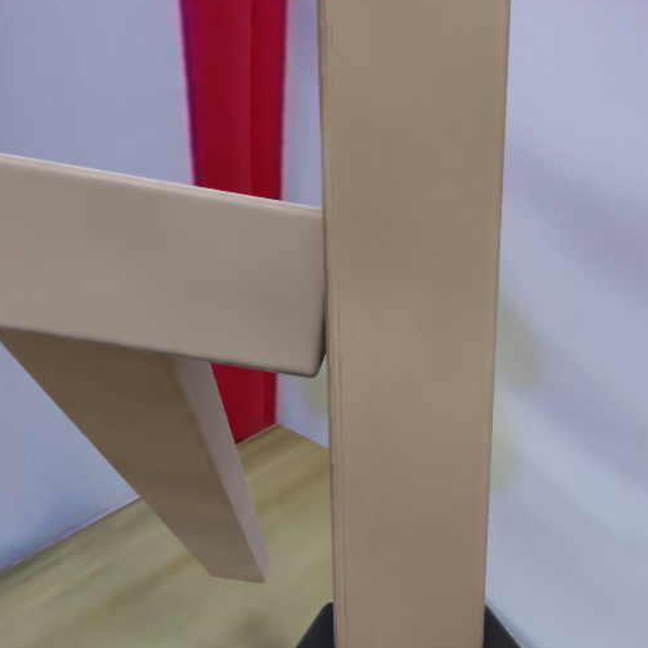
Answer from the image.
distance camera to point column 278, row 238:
7.1 centimetres
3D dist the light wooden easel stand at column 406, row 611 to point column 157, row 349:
4.2 centimetres
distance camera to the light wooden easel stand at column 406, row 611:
7.6 centimetres
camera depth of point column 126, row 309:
7.4 centimetres
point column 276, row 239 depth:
7.1 centimetres
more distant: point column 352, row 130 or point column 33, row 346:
point column 33, row 346
